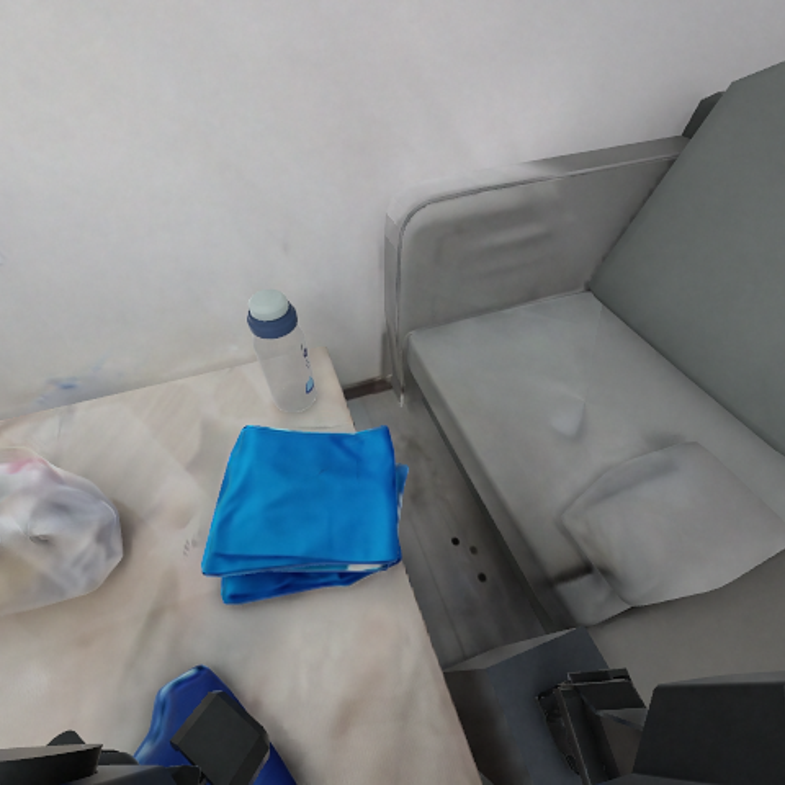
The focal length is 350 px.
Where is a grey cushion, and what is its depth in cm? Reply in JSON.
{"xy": [702, 529], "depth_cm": 53.8}
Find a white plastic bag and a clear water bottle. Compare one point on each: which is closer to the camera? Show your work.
White plastic bag: pixel (7, 540), depth: about 41.9 cm
Clear water bottle: pixel (293, 383), depth: about 59.4 cm
Depths: 41.9 < 59.4
Answer: white plastic bag
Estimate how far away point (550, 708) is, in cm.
38.2
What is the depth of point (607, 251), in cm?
93.1
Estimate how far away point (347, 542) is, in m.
0.434
